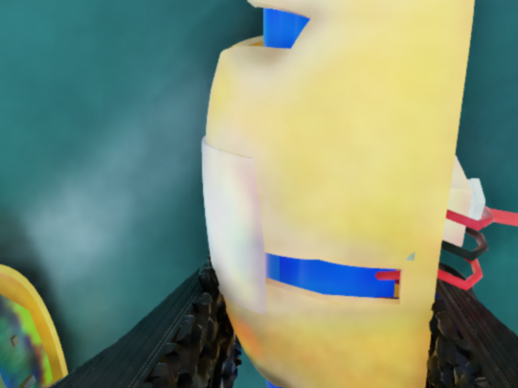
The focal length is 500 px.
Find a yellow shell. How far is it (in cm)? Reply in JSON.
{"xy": [296, 215], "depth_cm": 7.0}
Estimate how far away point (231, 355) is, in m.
0.09
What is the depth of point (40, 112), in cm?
9.2
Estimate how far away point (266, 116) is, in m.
0.07
